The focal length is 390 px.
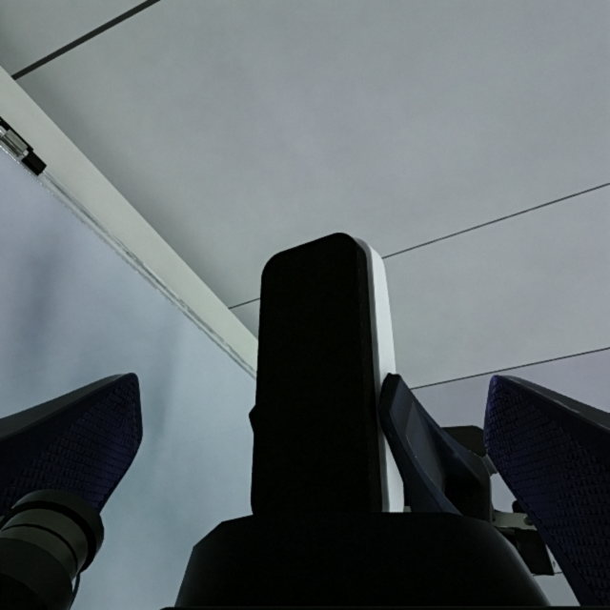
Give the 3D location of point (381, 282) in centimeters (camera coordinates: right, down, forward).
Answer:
(3.5, -1.0, 17.9)

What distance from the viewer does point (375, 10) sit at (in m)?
0.337

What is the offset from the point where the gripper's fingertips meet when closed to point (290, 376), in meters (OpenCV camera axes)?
(-0.009, 0.002, 0.054)

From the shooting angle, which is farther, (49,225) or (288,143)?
(288,143)

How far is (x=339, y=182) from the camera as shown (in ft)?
1.567

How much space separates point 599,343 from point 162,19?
2.910 ft

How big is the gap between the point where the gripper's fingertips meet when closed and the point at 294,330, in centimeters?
6.4

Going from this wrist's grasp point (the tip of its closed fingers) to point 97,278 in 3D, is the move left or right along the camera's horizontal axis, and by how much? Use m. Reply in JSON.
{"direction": "left", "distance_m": 0.192}

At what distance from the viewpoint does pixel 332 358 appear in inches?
6.27

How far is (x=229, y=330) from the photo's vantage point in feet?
1.986

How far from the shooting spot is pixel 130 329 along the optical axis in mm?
378

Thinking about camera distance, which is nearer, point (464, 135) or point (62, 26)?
point (62, 26)

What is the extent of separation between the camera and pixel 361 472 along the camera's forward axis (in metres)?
0.138

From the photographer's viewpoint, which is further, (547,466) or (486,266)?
(486,266)

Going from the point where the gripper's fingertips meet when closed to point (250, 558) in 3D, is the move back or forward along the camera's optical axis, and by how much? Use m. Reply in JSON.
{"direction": "back", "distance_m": 0.094}

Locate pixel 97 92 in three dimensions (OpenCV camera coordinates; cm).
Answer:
(-19.9, -20.3, 37.5)

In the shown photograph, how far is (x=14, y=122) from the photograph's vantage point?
0.339 meters

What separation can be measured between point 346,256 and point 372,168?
1.087ft

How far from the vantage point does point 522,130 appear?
0.439m

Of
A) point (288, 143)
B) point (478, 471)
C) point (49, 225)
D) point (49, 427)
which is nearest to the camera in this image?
point (49, 427)

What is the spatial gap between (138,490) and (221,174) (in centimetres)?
33.6

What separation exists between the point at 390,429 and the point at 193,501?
323mm

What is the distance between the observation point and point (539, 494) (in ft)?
0.298

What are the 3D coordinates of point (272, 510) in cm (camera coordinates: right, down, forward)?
(-1.3, 8.0, 15.3)

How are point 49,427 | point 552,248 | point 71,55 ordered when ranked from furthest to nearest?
point 552,248, point 71,55, point 49,427

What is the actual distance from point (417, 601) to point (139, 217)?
51.0 cm

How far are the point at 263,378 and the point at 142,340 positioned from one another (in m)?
0.258
